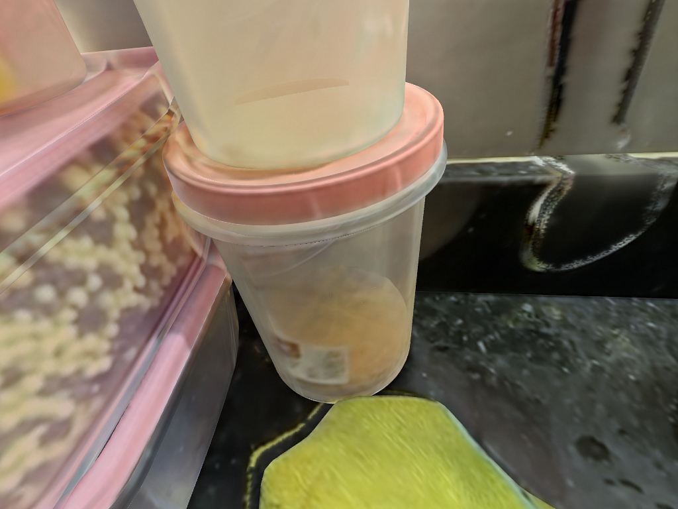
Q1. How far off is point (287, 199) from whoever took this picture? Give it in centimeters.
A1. 12.5

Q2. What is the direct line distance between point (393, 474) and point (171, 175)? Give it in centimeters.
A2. 15.7

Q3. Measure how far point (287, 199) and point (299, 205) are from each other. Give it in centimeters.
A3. 0.5

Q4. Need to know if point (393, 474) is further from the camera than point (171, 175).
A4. Yes.

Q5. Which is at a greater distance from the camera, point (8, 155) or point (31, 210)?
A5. point (8, 155)

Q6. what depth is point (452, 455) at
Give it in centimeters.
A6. 19.5

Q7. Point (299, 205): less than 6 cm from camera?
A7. No.

